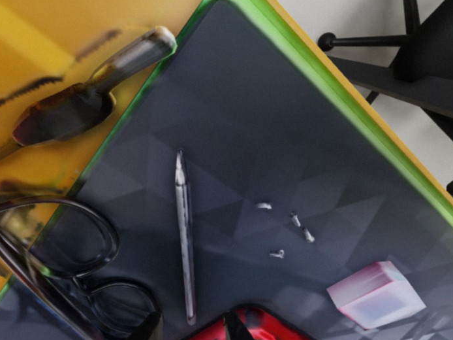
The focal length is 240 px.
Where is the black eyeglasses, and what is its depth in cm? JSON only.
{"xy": [24, 271], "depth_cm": 12.7}
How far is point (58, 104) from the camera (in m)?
0.098
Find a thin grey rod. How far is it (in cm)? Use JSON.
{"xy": [187, 256], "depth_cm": 15.3}
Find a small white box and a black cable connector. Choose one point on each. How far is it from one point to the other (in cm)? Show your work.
Small white box: at (380, 300), depth ≈ 16.8 cm
Black cable connector: at (62, 117), depth ≈ 9.9 cm
Difference across the image ≈ 21.9 cm
Depth difference = 16.8 - 9.9 = 6.9 cm
Distance = √(difference across the image² + depth difference²) = √(21.9² + 6.9²) = 23.0 cm
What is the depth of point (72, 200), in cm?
13.0
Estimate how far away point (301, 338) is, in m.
0.198
